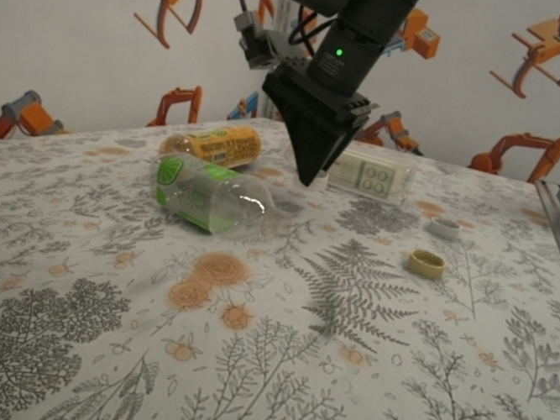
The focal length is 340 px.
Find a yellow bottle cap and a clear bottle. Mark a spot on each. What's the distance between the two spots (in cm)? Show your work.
Yellow bottle cap: pixel (429, 267), depth ≈ 30.5 cm
Clear bottle: pixel (199, 186), depth ≈ 31.9 cm
Difference across the image ≈ 22.3 cm
Depth difference = 31.9 − 30.5 = 1.4 cm
Total distance = √(difference across the image² + depth difference²) = √(22.3² + 1.4²) = 22.3 cm
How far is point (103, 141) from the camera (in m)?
0.594
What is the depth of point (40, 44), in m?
0.560
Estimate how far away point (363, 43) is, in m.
0.307
